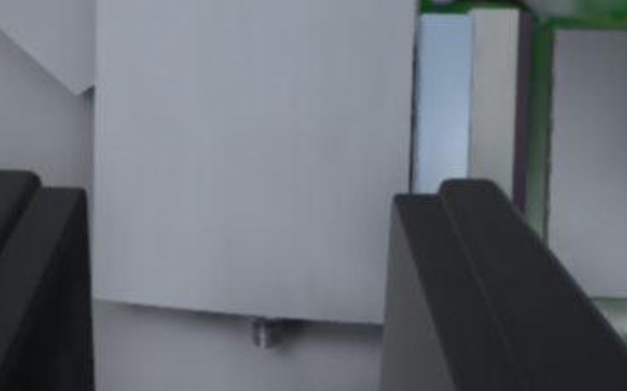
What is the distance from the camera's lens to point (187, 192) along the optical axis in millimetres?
104

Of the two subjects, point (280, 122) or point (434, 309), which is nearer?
point (434, 309)

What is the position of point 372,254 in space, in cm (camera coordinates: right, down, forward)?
(0.6, 0.6, 10.3)

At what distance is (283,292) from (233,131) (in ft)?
0.052

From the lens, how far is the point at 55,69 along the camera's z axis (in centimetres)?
10.7

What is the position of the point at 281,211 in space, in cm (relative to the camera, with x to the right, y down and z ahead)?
(-0.3, 0.2, 10.2)

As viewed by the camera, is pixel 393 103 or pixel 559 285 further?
pixel 393 103

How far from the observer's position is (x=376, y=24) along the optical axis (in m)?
0.102

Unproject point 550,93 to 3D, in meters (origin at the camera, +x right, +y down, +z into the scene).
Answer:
(0.023, -0.010, 0.105)

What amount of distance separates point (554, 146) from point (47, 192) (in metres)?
0.054

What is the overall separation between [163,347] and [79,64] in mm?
30

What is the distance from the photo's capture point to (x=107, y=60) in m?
0.105

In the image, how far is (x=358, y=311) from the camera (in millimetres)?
103

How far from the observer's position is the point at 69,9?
106 mm

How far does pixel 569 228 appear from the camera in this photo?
10.6cm

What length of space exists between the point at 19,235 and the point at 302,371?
5.5 centimetres

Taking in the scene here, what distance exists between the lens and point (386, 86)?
0.334 ft

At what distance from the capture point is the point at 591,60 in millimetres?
105

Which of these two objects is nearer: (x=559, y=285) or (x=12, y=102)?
(x=559, y=285)

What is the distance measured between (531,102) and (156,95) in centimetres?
3.6
